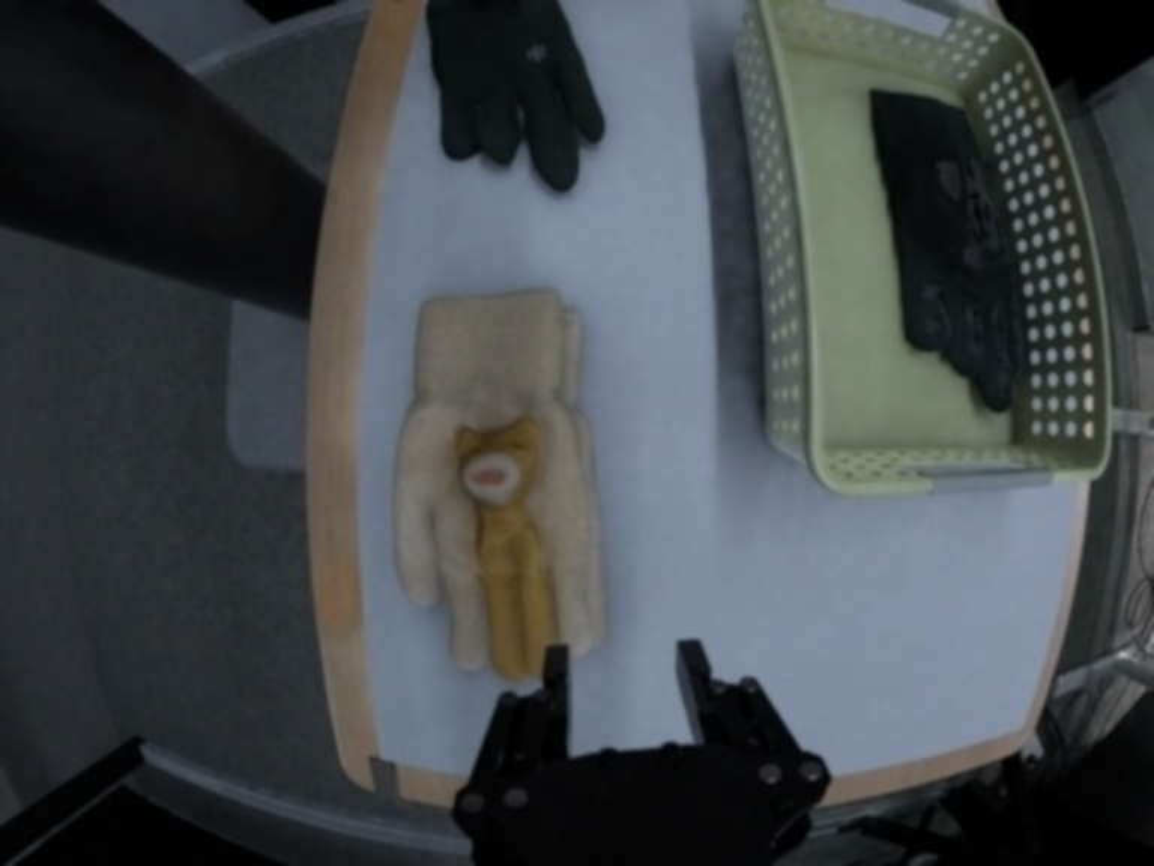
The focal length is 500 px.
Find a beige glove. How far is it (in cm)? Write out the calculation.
Location: (525, 543)
Opposite edges: (390, 488), (587, 483)
Span in pixels = √((587 - 390)² + (488 - 483)²) = 197 px
True span ≈ 9.2 cm
Distance = focal length · true span / span in pixels = 500 · 9.2 / 197 = 23.4 cm
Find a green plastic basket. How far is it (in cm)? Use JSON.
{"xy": [840, 317], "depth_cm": 25.0}
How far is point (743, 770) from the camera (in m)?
0.098
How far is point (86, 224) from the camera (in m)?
0.159
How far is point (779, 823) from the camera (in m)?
0.080
